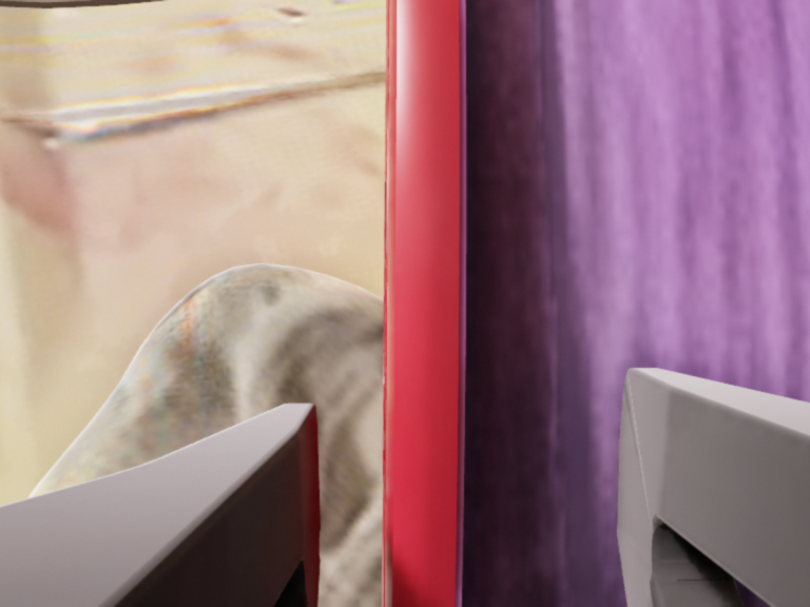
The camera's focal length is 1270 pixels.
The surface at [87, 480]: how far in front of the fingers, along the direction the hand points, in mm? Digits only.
105
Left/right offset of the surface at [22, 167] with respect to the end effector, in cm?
left 10.1
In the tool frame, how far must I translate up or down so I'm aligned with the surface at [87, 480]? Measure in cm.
down 6.6
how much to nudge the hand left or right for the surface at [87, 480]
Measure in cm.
left 6.2
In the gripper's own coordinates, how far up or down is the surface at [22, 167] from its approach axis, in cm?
down 4.0
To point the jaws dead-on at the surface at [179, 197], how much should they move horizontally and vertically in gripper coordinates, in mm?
left 61 and down 46
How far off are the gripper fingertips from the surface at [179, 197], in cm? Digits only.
22.2
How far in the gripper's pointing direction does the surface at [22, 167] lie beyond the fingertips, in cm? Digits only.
21.2
